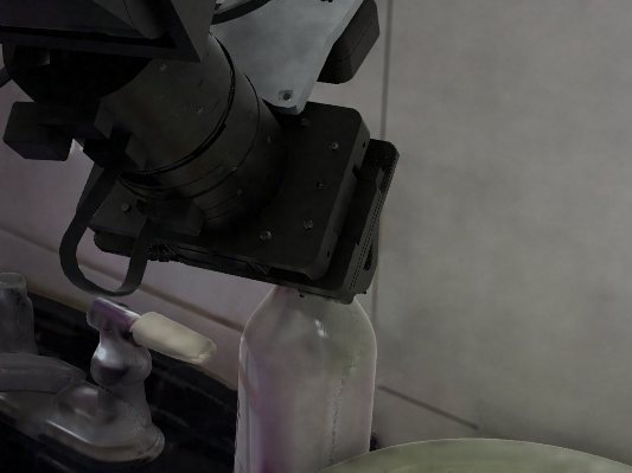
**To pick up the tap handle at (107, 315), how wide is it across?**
19 millimetres

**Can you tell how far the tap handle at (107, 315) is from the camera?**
678 millimetres

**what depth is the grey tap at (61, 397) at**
707 millimetres

